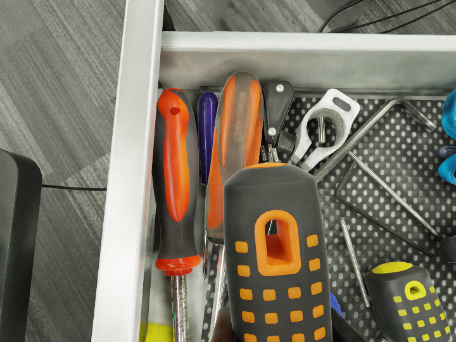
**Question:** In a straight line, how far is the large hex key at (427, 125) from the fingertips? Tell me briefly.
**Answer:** roughly 16.6 cm

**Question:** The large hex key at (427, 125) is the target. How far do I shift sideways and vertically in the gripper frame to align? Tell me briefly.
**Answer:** Move 11.1 cm right and 10.3 cm up.

